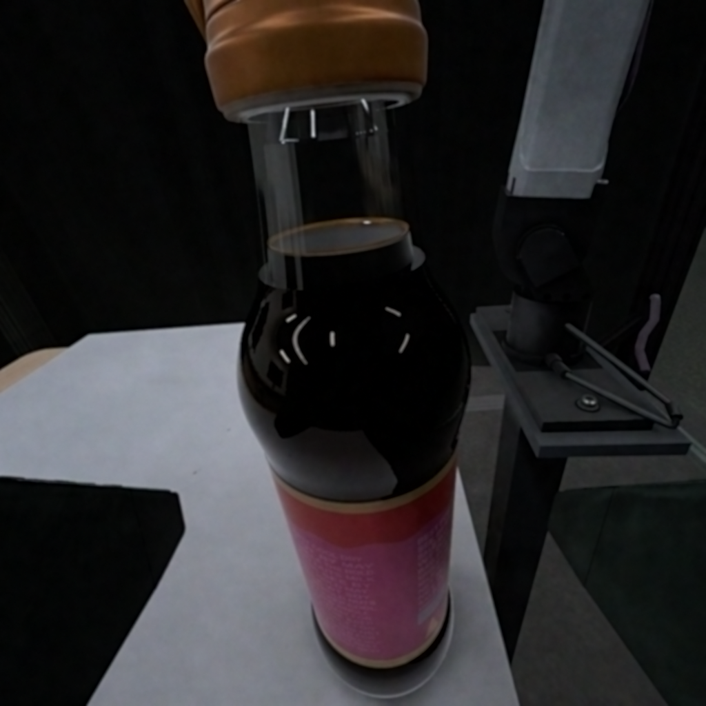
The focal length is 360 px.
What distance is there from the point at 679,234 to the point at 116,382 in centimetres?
138.2

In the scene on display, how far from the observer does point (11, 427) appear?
1.155 ft

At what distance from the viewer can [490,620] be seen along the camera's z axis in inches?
6.81

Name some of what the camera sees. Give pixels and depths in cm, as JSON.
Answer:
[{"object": "soy sauce bottle", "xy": [373, 538], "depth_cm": 9.6}]

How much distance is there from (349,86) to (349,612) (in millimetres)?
142

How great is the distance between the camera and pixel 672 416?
23.6 cm

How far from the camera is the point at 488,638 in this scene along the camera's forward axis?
16.7 centimetres

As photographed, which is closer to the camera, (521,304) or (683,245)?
(521,304)

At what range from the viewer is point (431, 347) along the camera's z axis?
7.7cm

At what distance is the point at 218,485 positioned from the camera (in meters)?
0.262

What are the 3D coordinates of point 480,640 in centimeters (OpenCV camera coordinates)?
(5.9, 13.4, 16.7)

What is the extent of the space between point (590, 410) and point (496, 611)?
43.2 cm

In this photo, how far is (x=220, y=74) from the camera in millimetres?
60

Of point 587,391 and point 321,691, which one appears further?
point 587,391

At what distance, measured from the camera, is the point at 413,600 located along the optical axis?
116mm

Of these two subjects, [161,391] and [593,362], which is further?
[161,391]

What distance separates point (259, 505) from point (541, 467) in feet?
0.963

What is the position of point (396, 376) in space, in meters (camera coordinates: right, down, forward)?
(0.009, 0.005, 0.074)
